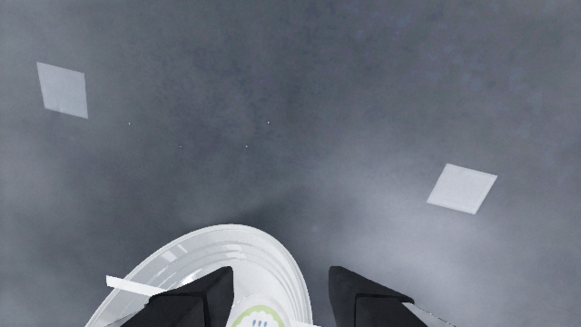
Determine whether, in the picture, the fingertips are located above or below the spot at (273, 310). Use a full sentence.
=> The fingertips appear above the spot at (273, 310) in the picture.
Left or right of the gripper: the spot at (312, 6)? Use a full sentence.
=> Relative to my fingers, the spot at (312, 6) is on my right.
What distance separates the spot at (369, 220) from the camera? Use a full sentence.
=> The camera sees the spot at (369, 220) at a depth of 12.0 cm.
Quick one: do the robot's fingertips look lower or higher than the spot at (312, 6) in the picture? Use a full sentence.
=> In the picture, the robot's fingertips appear lower than the spot at (312, 6).
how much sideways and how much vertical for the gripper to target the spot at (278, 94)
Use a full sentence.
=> The planar move that aligns the end effector with the spot at (278, 94) is 0.2 cm left and 6.0 cm up.
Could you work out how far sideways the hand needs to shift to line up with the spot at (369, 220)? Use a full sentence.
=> The lateral shift required before the jaws line up with the spot at (369, 220) is 3.9 cm right.
